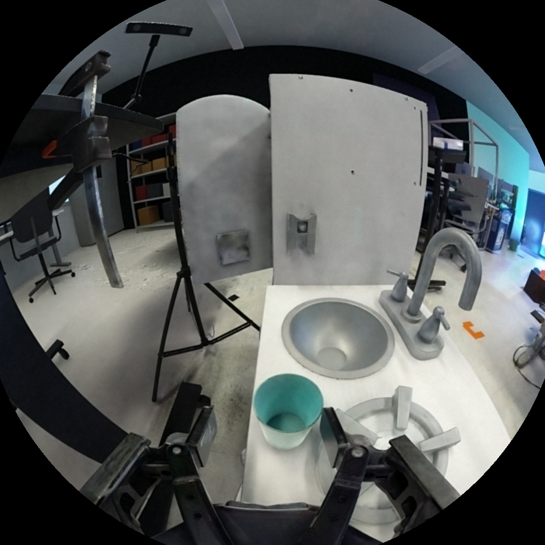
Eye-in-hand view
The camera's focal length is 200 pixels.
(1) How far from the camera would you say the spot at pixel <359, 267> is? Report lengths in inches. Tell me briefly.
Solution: Estimated at 14.2 in.
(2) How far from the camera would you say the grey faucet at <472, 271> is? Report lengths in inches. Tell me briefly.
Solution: Estimated at 5.3 in.
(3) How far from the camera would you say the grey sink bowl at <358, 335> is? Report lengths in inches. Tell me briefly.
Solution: Estimated at 12.0 in.
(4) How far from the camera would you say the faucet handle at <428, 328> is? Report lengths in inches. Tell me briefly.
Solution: Estimated at 7.8 in.
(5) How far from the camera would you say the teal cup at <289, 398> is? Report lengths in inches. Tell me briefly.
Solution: Estimated at 5.8 in.
